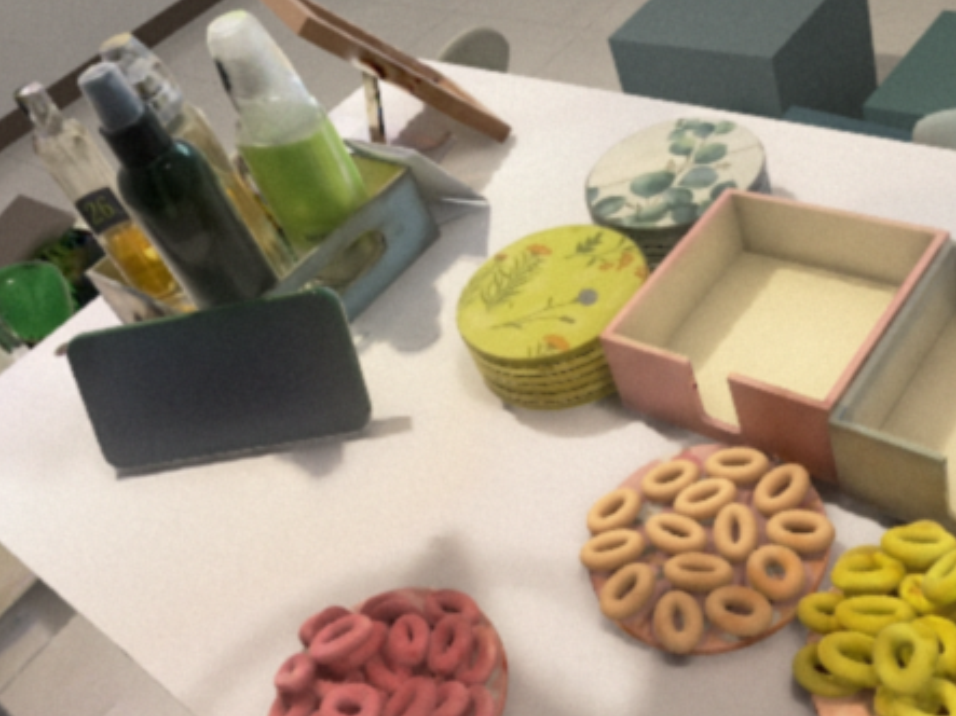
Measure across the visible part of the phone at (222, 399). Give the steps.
Physical span: about 8.0 cm
Edges: (205, 308), (233, 452)
Apparent span = sqrt((233 - 205)^2 + (452 - 308)^2) = 147 px
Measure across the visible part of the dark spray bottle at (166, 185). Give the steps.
Physical span: about 4.7 cm
Edges: (127, 210), (209, 160)
Apparent span = sqrt((209 - 127)^2 + (210 - 160)^2) = 96 px
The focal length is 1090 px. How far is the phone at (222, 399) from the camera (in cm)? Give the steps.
Distance = focal length * physical span / apparent span = 1090 * 8.0 / 147 = 59.3 cm
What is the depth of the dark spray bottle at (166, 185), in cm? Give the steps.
Distance = focal length * physical span / apparent span = 1090 * 4.7 / 96 = 53.4 cm
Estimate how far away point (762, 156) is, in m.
0.582
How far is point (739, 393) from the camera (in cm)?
45.8
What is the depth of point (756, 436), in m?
0.473
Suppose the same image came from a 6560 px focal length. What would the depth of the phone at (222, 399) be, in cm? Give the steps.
Distance = focal length * physical span / apparent span = 6560 * 8.0 / 147 = 357.0 cm
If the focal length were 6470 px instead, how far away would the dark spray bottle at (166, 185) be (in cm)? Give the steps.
Distance = focal length * physical span / apparent span = 6470 * 4.7 / 96 = 316.8 cm
